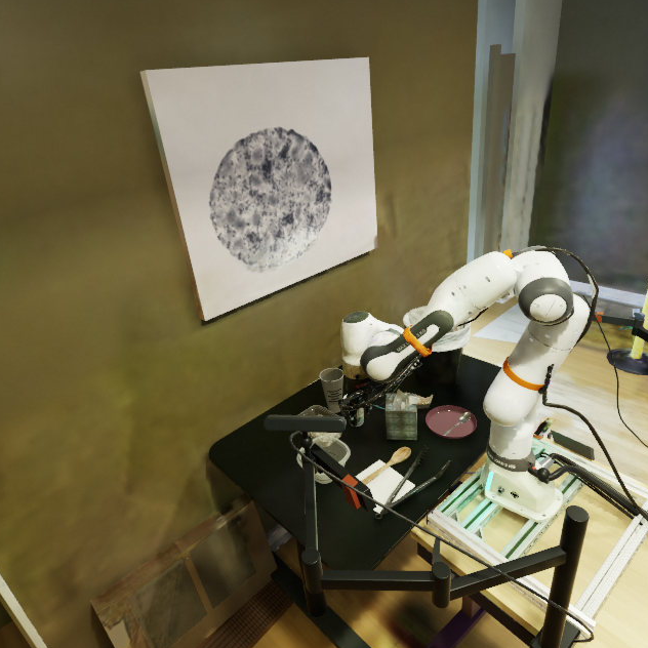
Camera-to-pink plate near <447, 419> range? 1.77 m.
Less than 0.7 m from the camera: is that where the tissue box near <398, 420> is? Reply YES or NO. NO
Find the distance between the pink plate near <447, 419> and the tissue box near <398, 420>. 0.23 m
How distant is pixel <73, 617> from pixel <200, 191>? Somewhere around 1.52 m.
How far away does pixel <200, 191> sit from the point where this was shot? Pixel <200, 191> sits about 1.43 m away.
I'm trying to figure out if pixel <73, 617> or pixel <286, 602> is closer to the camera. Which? Should be pixel <73, 617>.
